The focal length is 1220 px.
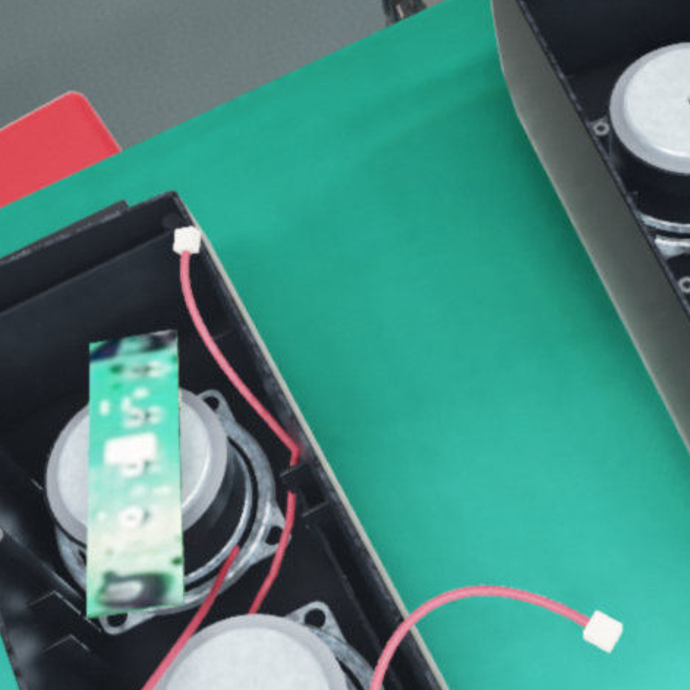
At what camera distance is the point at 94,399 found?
0.353 metres

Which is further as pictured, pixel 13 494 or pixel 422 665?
pixel 13 494

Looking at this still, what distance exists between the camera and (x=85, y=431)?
0.357m

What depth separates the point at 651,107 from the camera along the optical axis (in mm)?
381

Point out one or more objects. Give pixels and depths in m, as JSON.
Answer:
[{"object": "green circuit board", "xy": [117, 531], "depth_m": 0.330}]

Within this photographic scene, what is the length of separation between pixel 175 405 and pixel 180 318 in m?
0.061

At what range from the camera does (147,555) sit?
32.5 cm

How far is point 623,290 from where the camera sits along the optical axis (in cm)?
36.3

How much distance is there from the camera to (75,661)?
1.093 feet

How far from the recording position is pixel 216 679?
0.313 metres

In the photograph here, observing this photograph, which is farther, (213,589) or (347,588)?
(213,589)

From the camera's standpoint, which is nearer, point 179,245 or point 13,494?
point 179,245

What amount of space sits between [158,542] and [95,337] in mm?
90

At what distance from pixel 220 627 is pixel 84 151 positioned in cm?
63.2

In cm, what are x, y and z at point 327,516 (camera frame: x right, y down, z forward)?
(-0.5, 4.7, 33.3)

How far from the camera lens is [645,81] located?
38.7 centimetres

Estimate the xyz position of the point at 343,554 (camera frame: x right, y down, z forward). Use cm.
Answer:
(0.0, 6.2, 35.8)

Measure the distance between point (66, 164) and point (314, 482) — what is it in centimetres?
60.4
